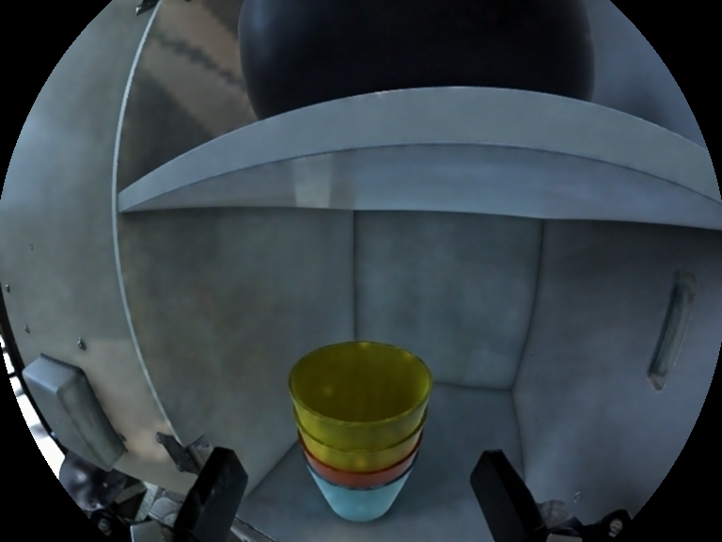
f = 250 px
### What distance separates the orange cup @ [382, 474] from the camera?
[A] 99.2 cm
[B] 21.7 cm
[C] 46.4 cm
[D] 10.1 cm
[D] 10.1 cm

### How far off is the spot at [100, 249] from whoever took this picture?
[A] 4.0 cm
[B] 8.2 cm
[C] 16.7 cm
[B] 8.2 cm

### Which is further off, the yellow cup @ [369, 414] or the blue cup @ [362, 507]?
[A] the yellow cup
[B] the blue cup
[A] the yellow cup

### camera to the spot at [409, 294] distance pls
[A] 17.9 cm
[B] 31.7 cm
[B] 31.7 cm

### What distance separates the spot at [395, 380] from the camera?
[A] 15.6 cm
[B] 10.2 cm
[A] 15.6 cm

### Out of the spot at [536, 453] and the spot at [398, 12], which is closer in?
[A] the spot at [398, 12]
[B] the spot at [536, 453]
[A] the spot at [398, 12]

